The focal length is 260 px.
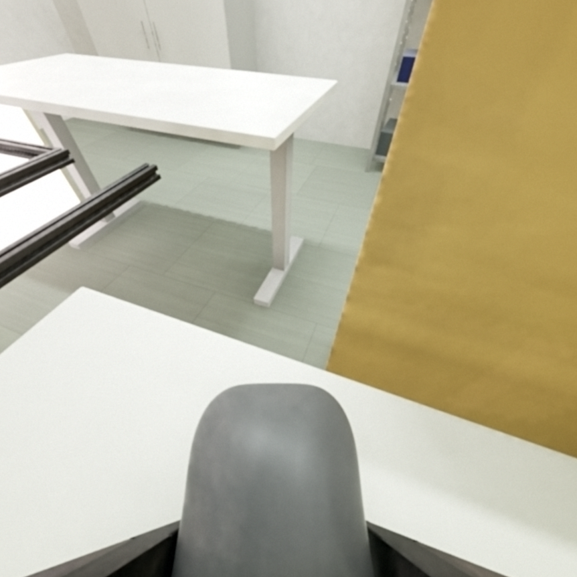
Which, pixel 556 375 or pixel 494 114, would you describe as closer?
pixel 494 114

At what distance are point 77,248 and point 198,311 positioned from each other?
852 mm

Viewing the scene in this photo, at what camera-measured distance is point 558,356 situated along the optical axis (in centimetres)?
21.6

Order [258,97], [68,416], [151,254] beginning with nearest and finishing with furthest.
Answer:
[68,416], [258,97], [151,254]

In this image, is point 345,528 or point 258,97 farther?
point 258,97

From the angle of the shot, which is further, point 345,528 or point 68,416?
point 68,416

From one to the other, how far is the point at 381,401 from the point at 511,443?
85 millimetres

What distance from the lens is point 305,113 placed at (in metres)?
0.790

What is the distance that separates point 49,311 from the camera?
113.8 centimetres

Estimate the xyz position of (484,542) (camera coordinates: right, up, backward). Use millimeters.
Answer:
(107, -141, -135)

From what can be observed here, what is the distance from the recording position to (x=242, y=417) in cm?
9.2

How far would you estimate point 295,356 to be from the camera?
3.336 feet

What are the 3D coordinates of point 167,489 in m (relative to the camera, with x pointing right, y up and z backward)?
(-0.073, -0.122, -0.146)

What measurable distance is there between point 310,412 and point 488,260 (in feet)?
0.552

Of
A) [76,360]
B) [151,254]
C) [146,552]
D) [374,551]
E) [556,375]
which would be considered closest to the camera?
[146,552]

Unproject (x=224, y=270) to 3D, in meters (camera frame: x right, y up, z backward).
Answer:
(-0.330, 0.079, -1.349)

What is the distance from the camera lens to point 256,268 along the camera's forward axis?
1365 millimetres

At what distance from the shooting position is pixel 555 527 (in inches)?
5.53

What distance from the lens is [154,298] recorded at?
1207 mm

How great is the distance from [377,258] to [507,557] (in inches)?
7.57

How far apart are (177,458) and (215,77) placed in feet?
4.073

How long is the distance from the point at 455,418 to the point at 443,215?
13.9 centimetres

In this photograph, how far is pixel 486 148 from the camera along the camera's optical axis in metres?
0.146
